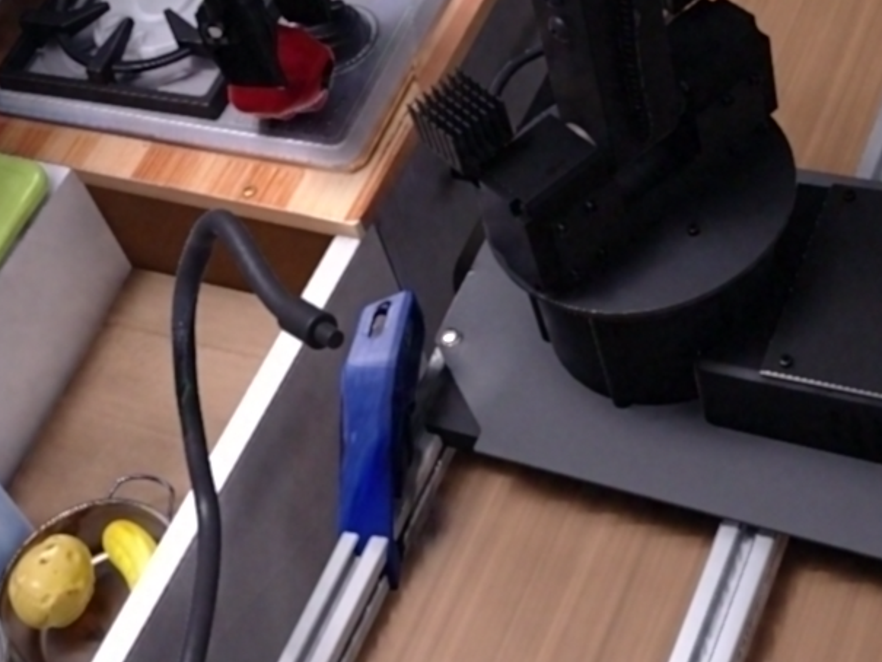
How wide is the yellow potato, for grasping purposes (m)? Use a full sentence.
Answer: The width across the yellow potato works out to 0.041 m.
